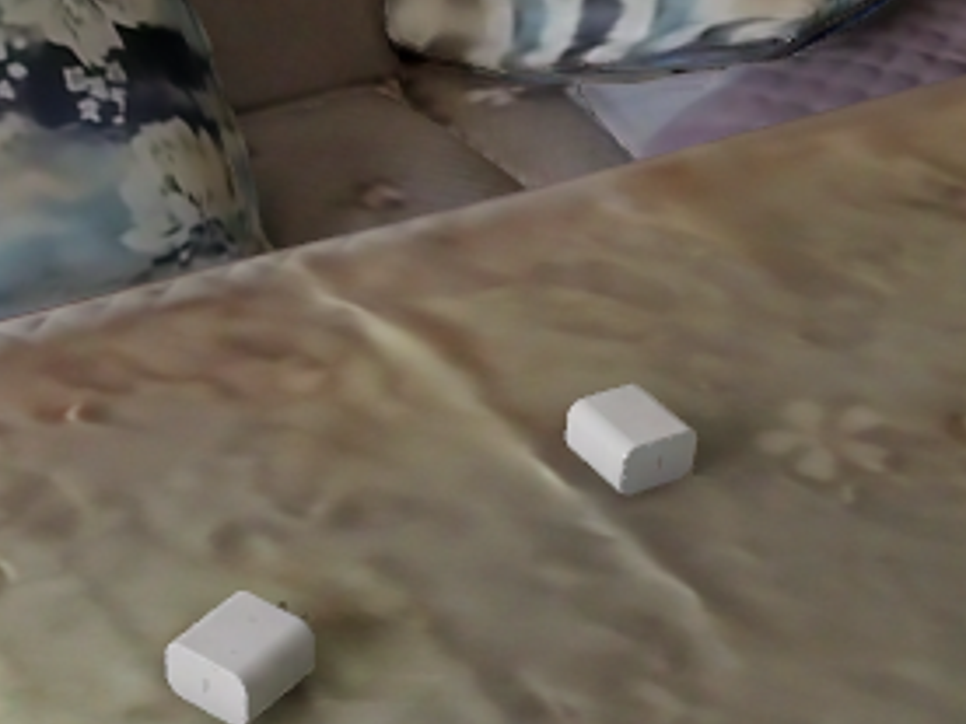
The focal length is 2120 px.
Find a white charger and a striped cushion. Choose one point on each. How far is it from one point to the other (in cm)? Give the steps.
White charger: pixel (656, 452), depth: about 95.1 cm
Striped cushion: pixel (659, 19), depth: about 190.8 cm
Gap across the image: about 40.2 cm
Depth gap = 190.8 - 95.1 = 95.7 cm
Distance = sqrt(gap across the image^2 + depth gap^2) = sqrt(40.2^2 + 95.7^2) = 103.8 cm
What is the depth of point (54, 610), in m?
0.89
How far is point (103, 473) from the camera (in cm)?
97.2
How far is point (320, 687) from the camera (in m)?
0.85
